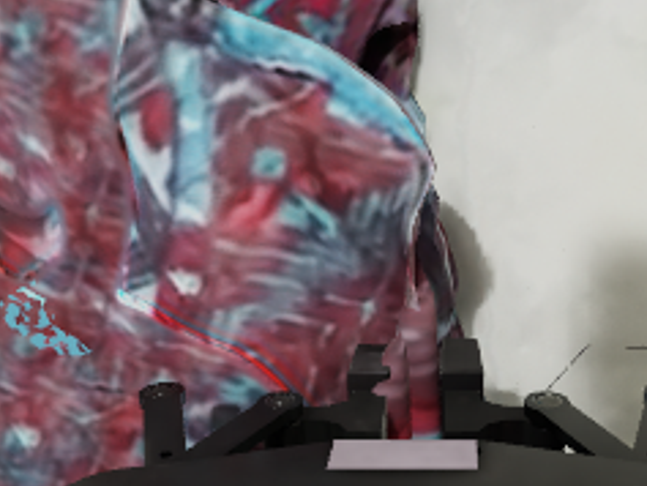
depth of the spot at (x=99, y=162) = 17.4 centimeters
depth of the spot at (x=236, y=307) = 17.3 centimeters
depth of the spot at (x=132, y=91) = 16.9 centimeters
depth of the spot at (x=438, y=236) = 21.1 centimeters
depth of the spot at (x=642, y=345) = 21.1 centimeters
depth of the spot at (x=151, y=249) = 17.6 centimeters
